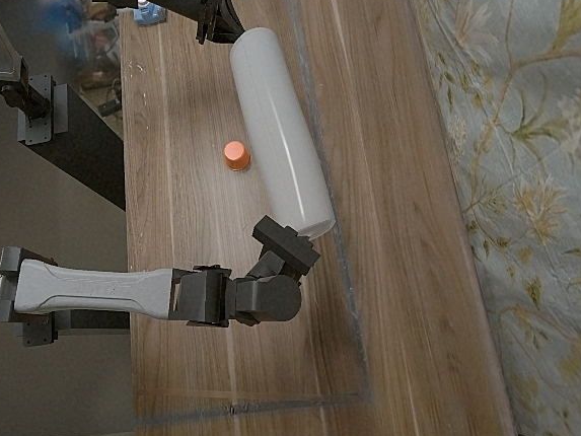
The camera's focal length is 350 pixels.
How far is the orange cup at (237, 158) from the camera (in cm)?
77.0
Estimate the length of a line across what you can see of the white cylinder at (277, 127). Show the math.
True span: about 41.6 cm
Edge pixels: (247, 31), (312, 239)
Span in the image = sqrt((312 - 247)^2 + (239 - 31)^2) = 218 px
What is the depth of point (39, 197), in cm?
189.6
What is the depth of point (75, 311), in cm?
82.8
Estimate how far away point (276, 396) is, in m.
0.714
